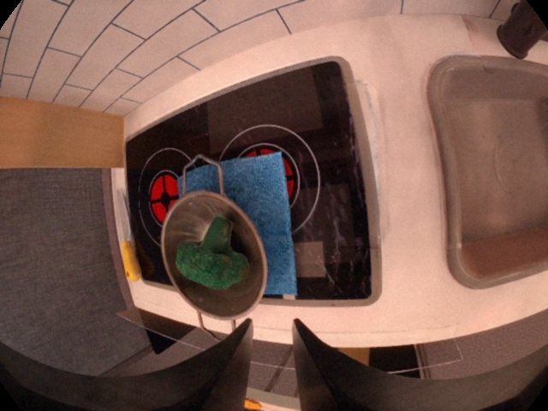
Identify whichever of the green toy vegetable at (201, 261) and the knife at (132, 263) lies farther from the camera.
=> The knife
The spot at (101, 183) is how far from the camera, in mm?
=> 315 mm
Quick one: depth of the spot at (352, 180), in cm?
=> 14.7 cm
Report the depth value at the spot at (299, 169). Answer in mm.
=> 161 mm
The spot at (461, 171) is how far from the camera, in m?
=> 0.166 m
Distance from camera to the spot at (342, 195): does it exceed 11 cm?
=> Yes
